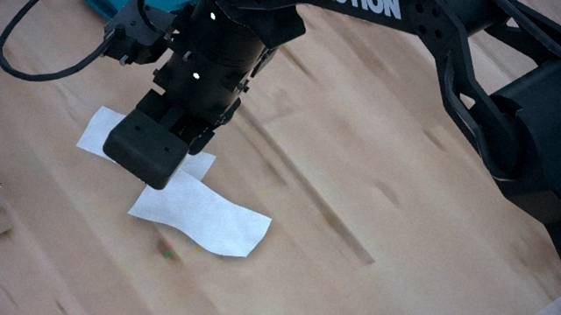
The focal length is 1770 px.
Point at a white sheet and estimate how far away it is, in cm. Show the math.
Location: (196, 214)
Opposite edges: (145, 187), (260, 240)
Apparent span = √((260 − 145)² + (240 − 187)²) = 127 px
True span ≈ 10.2 cm
Depth = focal length × true span / apparent span = 1770 × 10.2 / 127 = 142.2 cm
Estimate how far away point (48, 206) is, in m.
1.369
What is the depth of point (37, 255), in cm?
133.4
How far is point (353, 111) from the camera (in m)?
1.475
